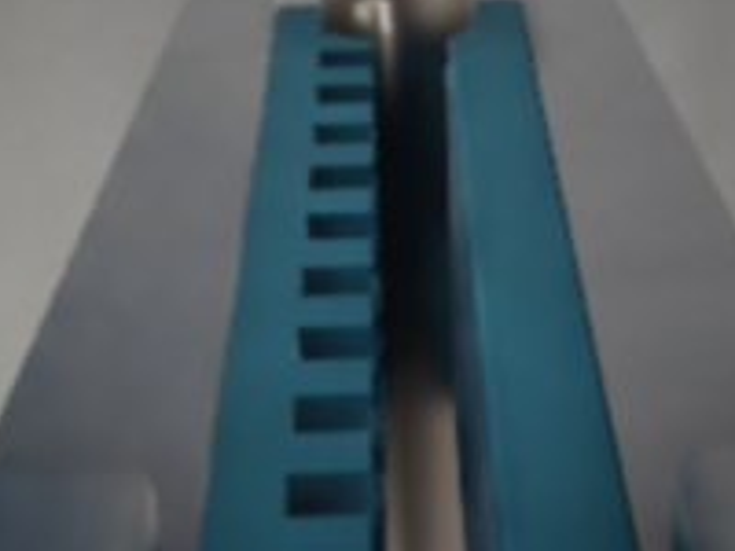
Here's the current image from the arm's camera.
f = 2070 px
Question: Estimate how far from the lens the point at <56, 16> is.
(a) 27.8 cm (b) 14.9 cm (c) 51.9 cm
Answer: (b)

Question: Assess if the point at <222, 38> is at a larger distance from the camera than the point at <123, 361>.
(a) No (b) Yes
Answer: (b)

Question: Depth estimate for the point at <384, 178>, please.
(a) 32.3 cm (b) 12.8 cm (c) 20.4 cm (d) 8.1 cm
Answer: (d)

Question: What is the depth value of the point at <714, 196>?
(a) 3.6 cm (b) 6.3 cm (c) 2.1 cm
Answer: (b)

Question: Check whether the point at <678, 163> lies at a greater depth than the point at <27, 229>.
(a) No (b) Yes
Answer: (a)

